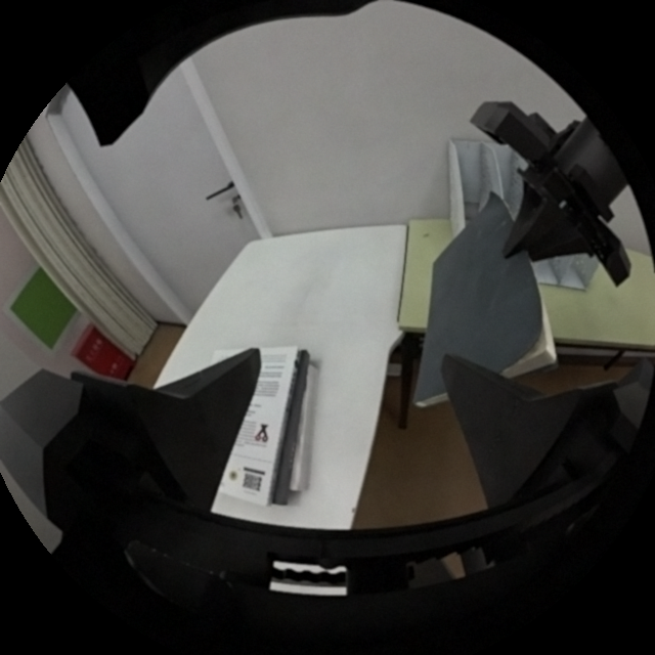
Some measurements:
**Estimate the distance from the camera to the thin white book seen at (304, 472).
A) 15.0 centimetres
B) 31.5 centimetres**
B) 31.5 centimetres

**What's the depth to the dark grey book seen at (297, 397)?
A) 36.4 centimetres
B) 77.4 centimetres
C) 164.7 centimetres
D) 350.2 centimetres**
A) 36.4 centimetres

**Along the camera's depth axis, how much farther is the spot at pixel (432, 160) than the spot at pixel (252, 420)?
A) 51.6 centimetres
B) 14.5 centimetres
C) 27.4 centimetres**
B) 14.5 centimetres

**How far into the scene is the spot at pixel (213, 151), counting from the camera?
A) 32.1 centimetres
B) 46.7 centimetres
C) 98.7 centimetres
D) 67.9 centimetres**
D) 67.9 centimetres

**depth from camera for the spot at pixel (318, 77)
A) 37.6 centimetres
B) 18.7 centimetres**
A) 37.6 centimetres

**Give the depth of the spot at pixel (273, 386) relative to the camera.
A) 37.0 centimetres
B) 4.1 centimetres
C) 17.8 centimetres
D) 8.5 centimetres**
A) 37.0 centimetres

